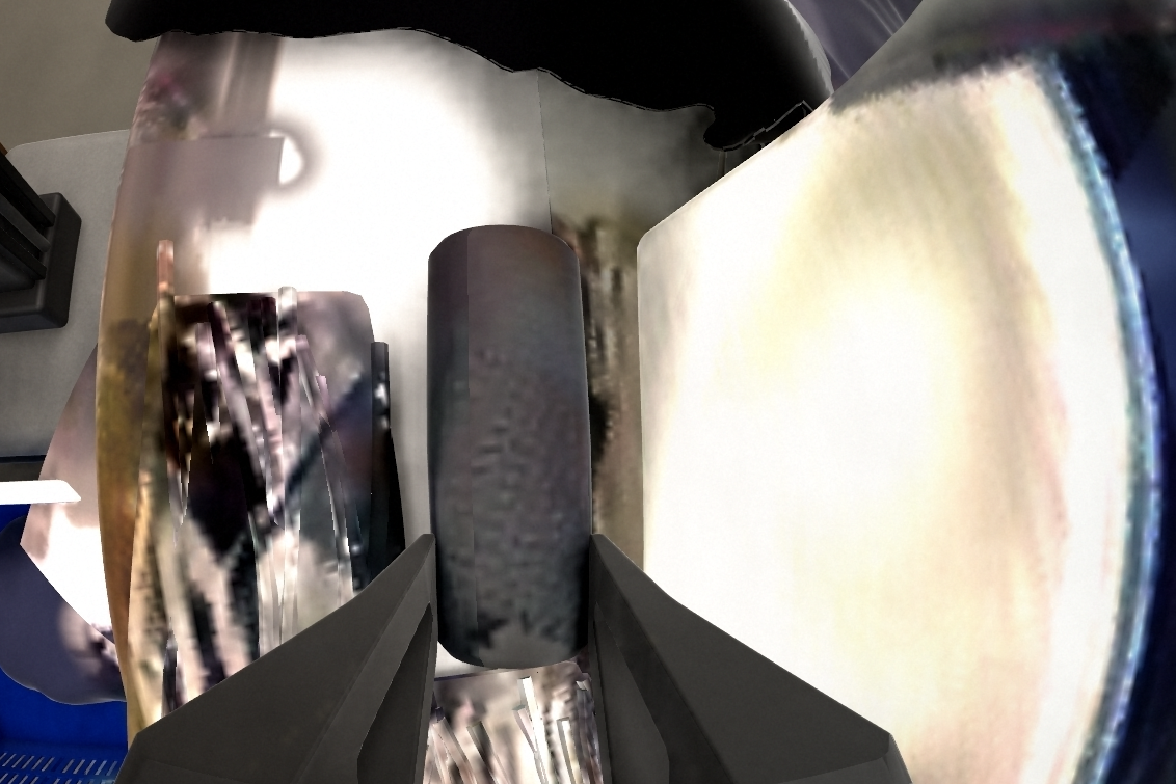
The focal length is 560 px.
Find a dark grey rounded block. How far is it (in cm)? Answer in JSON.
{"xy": [529, 420], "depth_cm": 10.2}
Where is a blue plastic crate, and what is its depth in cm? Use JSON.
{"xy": [52, 712], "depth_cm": 62.9}
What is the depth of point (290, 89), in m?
0.128
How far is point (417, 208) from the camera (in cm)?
14.0
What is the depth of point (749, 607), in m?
0.107
